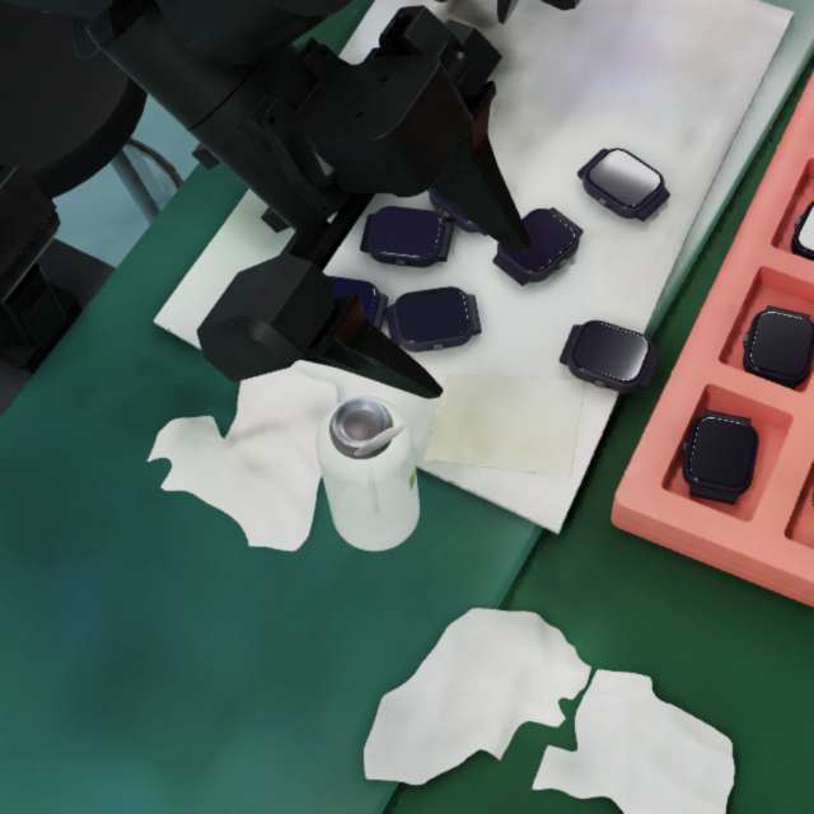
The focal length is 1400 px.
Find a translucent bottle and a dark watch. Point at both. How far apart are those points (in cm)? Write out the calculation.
Translucent bottle: at (365, 518), depth ≈ 82.9 cm
Dark watch: at (410, 322), depth ≈ 93.5 cm
Gap across the image ≈ 12.5 cm
Depth gap = 93.5 - 82.9 = 10.6 cm
Total distance = √(gap across the image² + depth gap²) = √(12.5² + 10.6²) = 16.4 cm
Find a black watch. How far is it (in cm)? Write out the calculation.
Location: (717, 466)
Edge pixels: (681, 449), (755, 464)
Size in pixels = √((755 - 681)² + (464 - 449)²) = 76 px
Real size ≈ 4.6 cm
Distance from the camera = focal length × real size / size in pixels = 1400 × 4.6 / 76 = 84.7 cm
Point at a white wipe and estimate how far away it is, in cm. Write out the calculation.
Location: (613, 711)
Edge pixels: (575, 728), (733, 770)
Size in pixels = √((733 - 575)² + (770 - 728)²) = 163 px
Real size ≈ 9.4 cm
Distance from the camera = focal length × real size / size in pixels = 1400 × 9.4 / 163 = 80.7 cm
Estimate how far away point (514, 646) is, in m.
0.847
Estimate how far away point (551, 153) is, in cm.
101.5
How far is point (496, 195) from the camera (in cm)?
64.1
